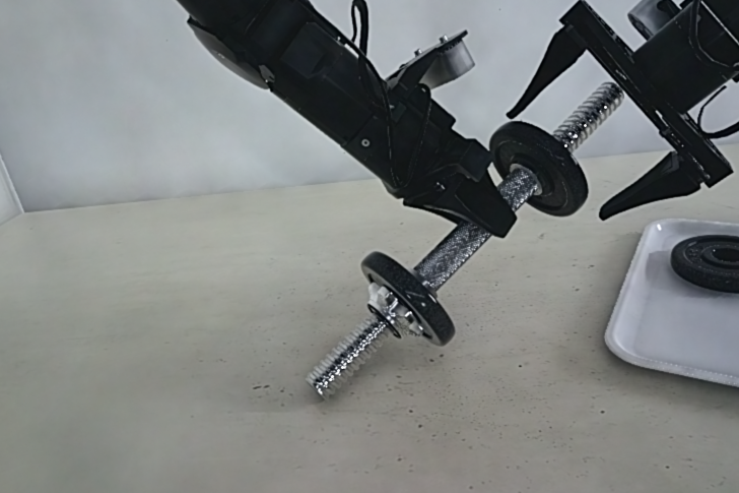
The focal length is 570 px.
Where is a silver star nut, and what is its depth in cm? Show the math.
Pixel: (397, 316)
Edge pixels: (368, 290), (415, 337)
Size in pixels = sqrt((415 - 368)^2 + (337 - 290)^2) = 66 px
Real size: about 5.1 cm
Depth = focal length * real size / size in pixels = 570 * 5.1 / 66 = 44.0 cm
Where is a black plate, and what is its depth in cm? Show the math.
Pixel: (548, 157)
Edge pixels: (498, 127), (579, 208)
Size in pixels = sqrt((579 - 498)^2 + (208 - 127)^2) = 115 px
Real size: about 9.2 cm
Depth = focal length * real size / size in pixels = 570 * 9.2 / 115 = 45.6 cm
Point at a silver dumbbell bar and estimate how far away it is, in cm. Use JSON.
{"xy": [362, 339], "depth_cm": 42.4}
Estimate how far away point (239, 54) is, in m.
0.35
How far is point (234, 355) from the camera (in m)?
0.50
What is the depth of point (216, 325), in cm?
54.5
